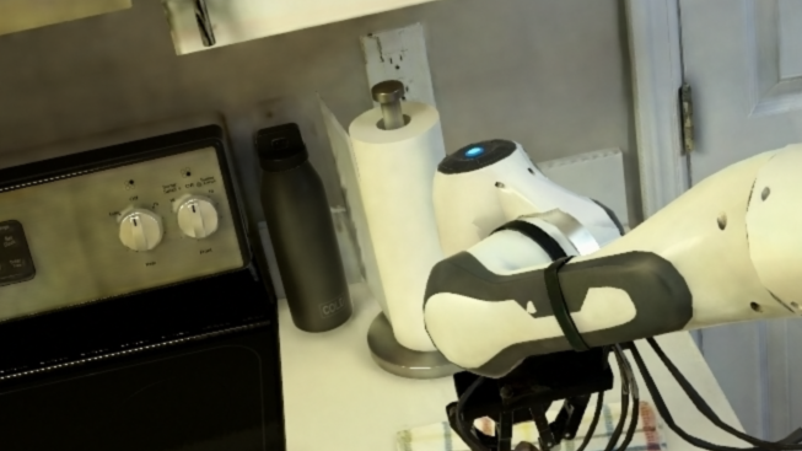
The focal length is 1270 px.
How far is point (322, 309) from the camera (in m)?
1.597
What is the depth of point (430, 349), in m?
1.513
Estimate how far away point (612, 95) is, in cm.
163.1
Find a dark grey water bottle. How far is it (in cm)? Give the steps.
Position in the image: (306, 219)
Edge pixels: (275, 255), (337, 240)
Apparent size = √((337 - 275)² + (255 - 240)²) = 64 px
True size ≈ 8.0 cm
Distance from the camera = focal length · true size / apparent size = 1270 · 8.0 / 64 = 158.8 cm
